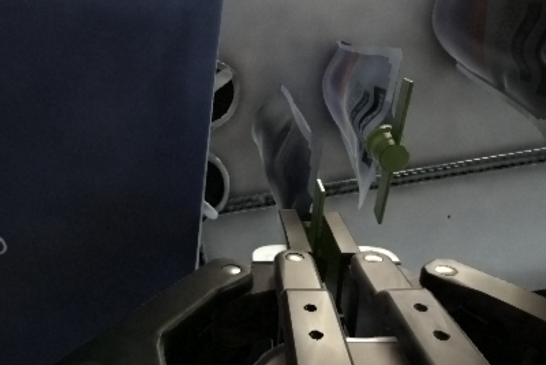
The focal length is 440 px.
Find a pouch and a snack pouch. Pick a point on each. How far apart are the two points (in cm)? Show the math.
Pouch: at (272, 127), depth ≈ 22.7 cm
Snack pouch: at (371, 85), depth ≈ 21.6 cm
Offset across the image ≈ 5.2 cm
Depth offset = 22.7 − 21.6 = 1.1 cm
Distance = √(offset across the image² + depth offset²) = √(5.2² + 1.1²) = 5.3 cm
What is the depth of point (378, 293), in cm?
10.4
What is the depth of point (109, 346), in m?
0.089
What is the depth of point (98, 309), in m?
0.214
